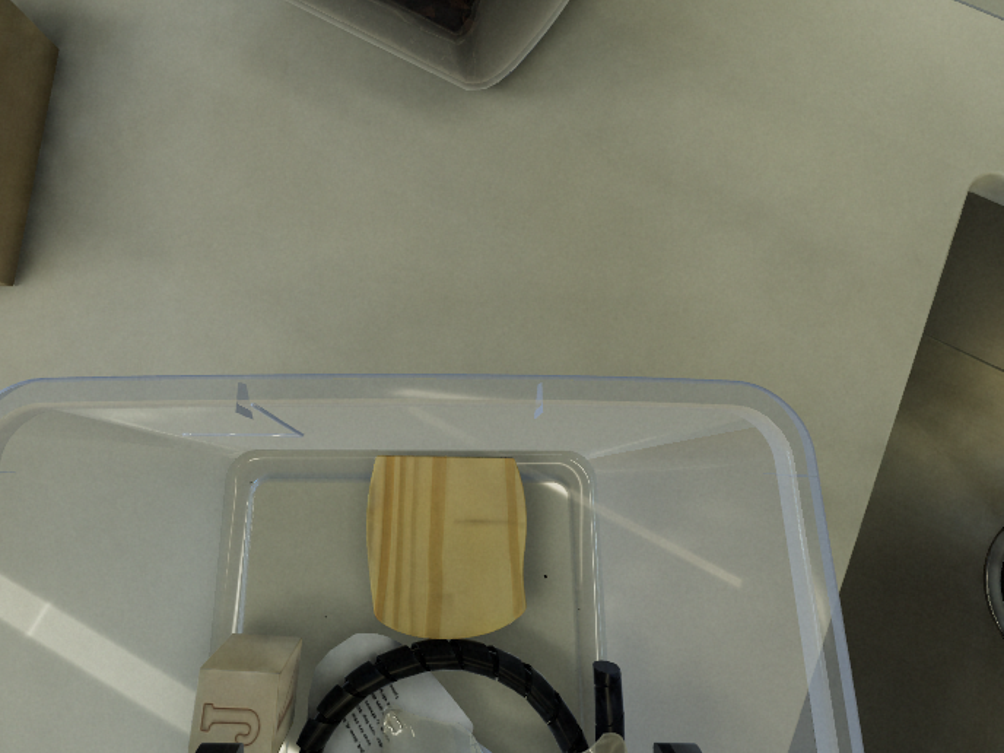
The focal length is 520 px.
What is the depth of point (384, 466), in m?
0.21
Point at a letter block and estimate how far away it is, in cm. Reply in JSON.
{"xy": [261, 704], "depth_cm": 17.7}
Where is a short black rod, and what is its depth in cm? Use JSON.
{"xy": [606, 709], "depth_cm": 19.0}
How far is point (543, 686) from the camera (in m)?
0.20
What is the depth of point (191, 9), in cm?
27.8
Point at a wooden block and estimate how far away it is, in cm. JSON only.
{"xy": [445, 510], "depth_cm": 21.2}
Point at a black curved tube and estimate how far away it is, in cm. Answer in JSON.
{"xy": [334, 712], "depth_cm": 19.3}
